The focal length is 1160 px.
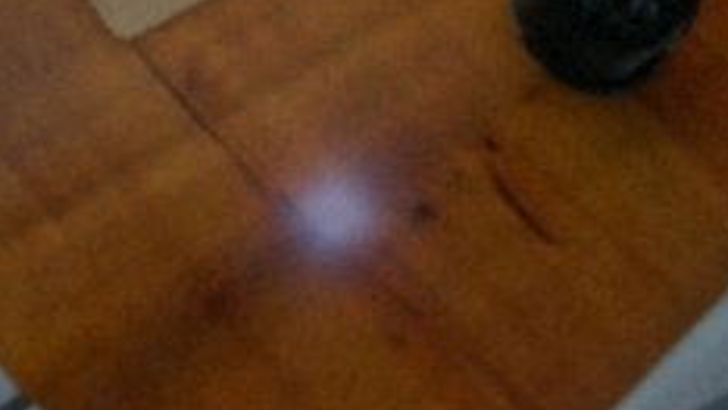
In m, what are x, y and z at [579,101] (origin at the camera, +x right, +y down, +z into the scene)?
(0.150, -0.072, 0.794)

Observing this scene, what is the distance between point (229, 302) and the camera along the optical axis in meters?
0.656

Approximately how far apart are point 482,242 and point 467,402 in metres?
0.105

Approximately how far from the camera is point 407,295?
69.0 centimetres

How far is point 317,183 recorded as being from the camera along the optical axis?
70.5cm

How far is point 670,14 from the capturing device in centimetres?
78.5

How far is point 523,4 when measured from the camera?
79.0cm

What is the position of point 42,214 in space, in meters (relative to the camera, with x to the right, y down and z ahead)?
(-0.172, 0.005, 0.648)

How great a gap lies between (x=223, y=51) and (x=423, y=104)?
13.0 cm

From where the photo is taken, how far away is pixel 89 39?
0.699 metres

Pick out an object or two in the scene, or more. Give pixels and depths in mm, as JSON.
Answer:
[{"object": "round black container", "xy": [607, 89], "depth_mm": 790}]

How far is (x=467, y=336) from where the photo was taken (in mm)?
689

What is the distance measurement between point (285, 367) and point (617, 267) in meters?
0.233

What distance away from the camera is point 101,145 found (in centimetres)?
67.5
